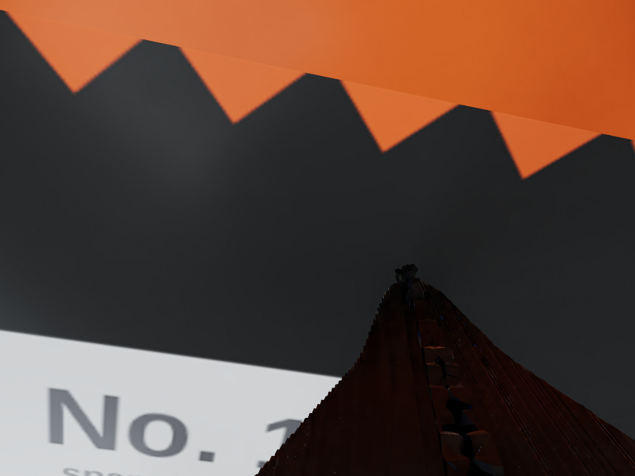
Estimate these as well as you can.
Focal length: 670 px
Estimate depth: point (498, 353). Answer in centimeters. 7 centimeters
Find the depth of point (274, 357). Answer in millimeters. 125 millimeters
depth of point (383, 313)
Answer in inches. 4 inches
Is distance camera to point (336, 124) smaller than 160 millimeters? Yes
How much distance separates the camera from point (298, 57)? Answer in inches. 4 inches
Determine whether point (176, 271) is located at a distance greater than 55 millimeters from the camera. Yes
